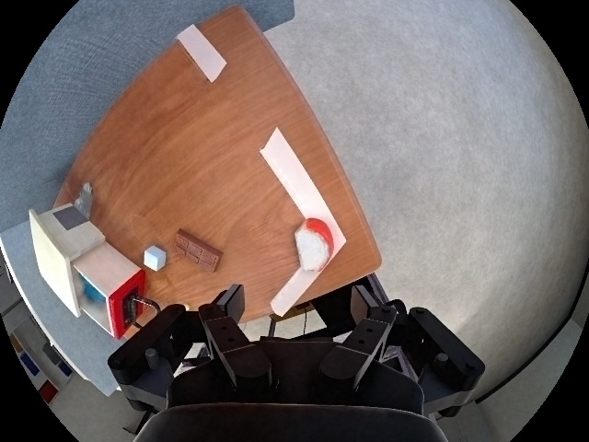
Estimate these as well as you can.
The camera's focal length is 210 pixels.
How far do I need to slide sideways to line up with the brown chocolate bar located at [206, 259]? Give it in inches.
Left: 4.6 in.
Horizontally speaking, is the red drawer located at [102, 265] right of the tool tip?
No.
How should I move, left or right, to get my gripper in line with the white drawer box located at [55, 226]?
Left.
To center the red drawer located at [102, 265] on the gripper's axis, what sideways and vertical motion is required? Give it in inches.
Left: 11.8 in, down: 0.8 in.
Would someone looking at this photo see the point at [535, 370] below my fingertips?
Yes.
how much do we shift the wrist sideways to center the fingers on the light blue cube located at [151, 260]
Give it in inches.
Left: 8.0 in.
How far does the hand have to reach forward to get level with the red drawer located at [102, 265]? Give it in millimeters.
72 mm.
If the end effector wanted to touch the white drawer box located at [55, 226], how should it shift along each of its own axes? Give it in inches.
Left: 15.8 in, up: 1.7 in, forward: 1.5 in.
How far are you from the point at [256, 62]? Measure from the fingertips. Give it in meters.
0.240 m.
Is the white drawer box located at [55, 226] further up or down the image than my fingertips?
Up.
